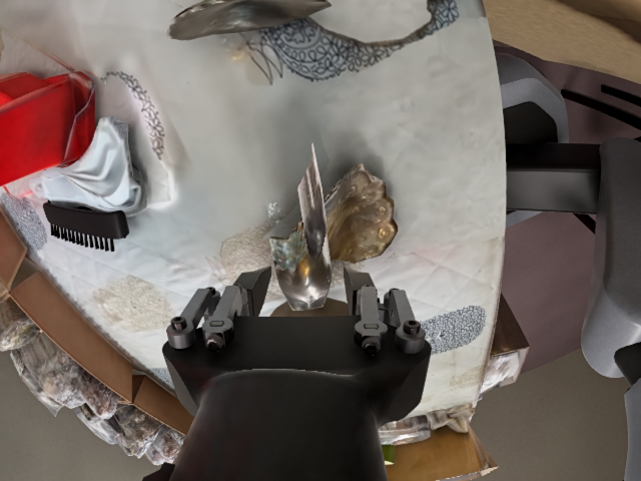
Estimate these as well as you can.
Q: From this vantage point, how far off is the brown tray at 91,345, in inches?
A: 11.9 in
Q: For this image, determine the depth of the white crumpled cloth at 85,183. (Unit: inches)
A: 6.0 in
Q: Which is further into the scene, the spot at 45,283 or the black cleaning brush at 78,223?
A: the spot at 45,283
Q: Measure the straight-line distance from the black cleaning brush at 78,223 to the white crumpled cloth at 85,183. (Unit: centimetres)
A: 6.6 cm
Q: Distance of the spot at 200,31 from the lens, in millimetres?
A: 116 mm
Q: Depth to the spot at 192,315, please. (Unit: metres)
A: 0.096 m
